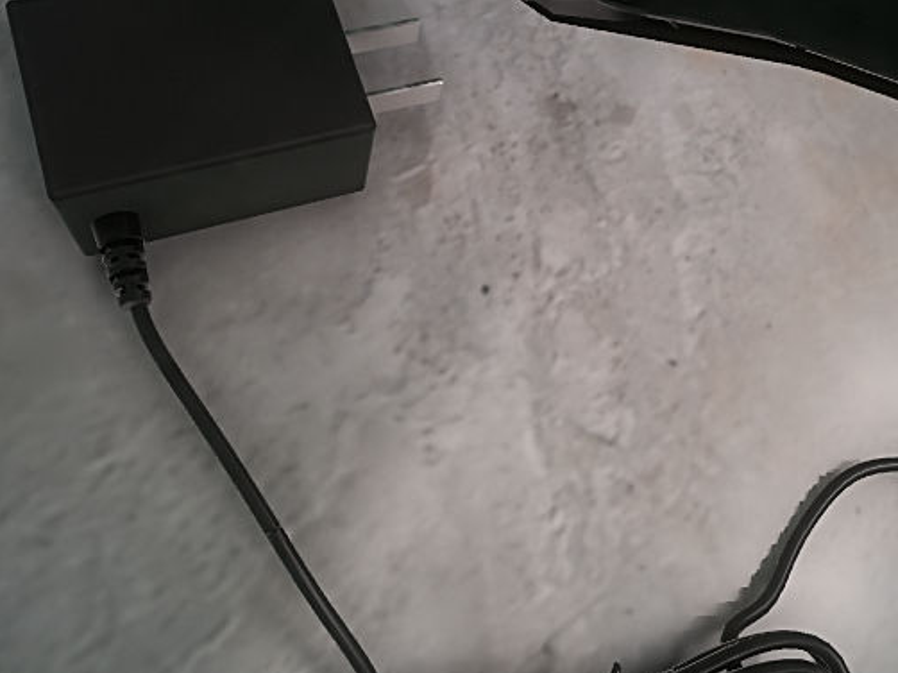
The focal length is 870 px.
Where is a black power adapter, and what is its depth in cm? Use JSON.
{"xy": [228, 131], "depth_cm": 13.1}
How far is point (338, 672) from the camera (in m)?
0.130
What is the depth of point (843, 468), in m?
0.159
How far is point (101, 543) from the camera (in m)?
0.130
